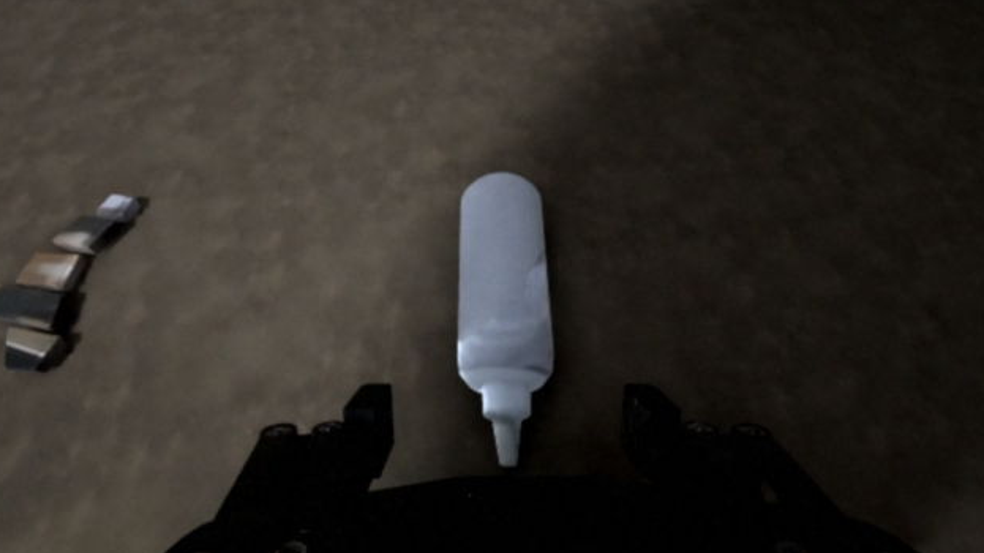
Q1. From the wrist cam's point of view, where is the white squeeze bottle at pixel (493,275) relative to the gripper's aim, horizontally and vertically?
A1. left by 3mm and up by 31mm

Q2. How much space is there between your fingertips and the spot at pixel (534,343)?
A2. 54mm

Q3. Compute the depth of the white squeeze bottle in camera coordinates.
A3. 178mm

